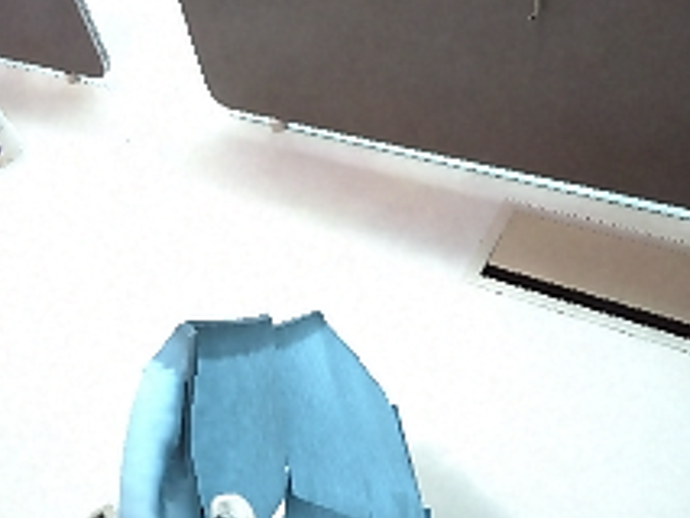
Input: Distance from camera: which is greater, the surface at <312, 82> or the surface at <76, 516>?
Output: the surface at <312, 82>
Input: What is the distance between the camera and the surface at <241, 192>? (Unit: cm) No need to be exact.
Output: 83 centimeters
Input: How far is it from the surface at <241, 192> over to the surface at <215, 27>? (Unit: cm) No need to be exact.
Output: 20 centimeters
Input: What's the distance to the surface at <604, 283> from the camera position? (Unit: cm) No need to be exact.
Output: 69 centimeters
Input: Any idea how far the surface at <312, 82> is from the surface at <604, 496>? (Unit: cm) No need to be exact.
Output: 51 centimeters
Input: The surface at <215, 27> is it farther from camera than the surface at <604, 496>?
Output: yes
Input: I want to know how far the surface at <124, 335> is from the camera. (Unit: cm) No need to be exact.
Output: 71 centimeters
